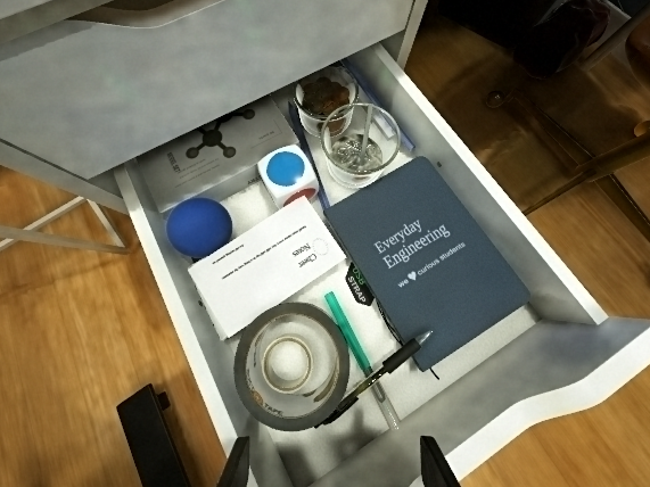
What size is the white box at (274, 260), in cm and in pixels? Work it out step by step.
Real size ≈ 13.8 cm
Edge pixels: (204, 305), (327, 228)
Apparent size = √((327 − 204)² + (305 − 228)²) = 145 px
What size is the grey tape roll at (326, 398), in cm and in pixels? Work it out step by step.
Real size ≈ 9.9 cm
Edge pixels: (233, 366), (350, 366)
Apparent size = 350 − 233 = 117 px
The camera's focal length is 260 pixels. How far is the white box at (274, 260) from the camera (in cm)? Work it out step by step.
Distance from the camera = focal length × real size / apparent size = 260 × 13.8 / 145 = 24.7 cm
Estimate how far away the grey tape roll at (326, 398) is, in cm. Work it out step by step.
Distance from the camera = focal length × real size / apparent size = 260 × 9.9 / 117 = 22.0 cm
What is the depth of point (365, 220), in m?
0.28
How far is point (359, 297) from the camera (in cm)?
28.2
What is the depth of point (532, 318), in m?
0.28
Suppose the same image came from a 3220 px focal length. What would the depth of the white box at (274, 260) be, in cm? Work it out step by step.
Distance from the camera = focal length × real size / apparent size = 3220 × 13.8 / 145 = 306.5 cm
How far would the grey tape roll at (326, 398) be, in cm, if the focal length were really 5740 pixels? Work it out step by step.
Distance from the camera = focal length × real size / apparent size = 5740 × 9.9 / 117 = 485.7 cm
